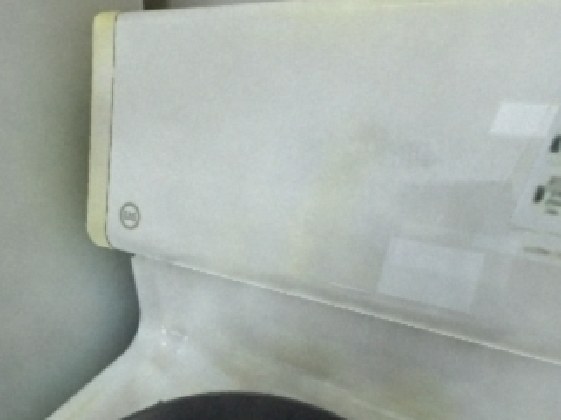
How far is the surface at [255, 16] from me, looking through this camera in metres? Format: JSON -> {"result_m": 0.239}
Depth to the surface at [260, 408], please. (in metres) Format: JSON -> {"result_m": 0.213}
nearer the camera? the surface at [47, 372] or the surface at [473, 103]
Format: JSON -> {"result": "surface at [473, 103]"}
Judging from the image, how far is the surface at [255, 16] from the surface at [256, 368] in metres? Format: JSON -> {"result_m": 0.251}
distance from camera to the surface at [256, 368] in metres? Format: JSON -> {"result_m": 0.319}
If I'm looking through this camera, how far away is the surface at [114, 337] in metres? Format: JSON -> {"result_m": 0.365}
